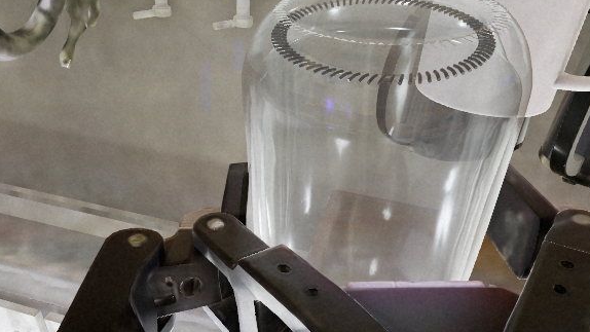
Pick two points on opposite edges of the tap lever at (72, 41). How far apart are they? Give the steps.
True span ~ 7.4 cm
Edges: (64, 67), (79, 20)
Apparent span = sqrt((79 - 64)**2 + (67 - 20)**2) = 49 px
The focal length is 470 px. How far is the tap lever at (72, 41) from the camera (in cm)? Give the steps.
Depth = focal length * true span / apparent span = 470 * 7.4 / 49 = 71.0 cm
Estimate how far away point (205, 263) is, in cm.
11.6
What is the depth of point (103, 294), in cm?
9.5
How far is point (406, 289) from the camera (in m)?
0.10
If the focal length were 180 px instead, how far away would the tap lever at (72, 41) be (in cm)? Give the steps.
Depth = focal length * true span / apparent span = 180 * 7.4 / 49 = 27.2 cm
